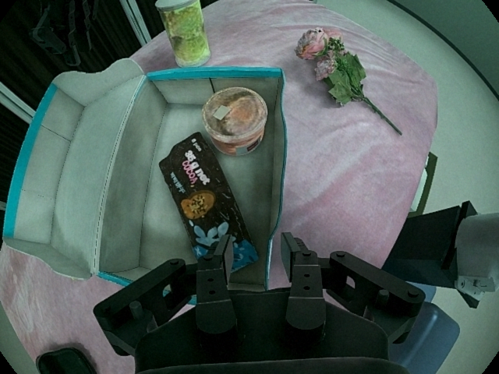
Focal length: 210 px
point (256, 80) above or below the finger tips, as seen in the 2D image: Above.
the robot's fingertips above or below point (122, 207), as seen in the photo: Below.
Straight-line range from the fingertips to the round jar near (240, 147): 16 cm.
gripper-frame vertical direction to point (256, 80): Up.
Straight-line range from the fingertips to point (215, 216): 12 cm.
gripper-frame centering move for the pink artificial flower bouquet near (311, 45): Right: 9 cm, up: 26 cm.
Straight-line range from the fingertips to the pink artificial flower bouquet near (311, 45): 31 cm.
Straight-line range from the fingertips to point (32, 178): 39 cm.
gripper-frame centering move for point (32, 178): Left: 38 cm, up: 5 cm.
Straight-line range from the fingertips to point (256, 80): 22 cm.
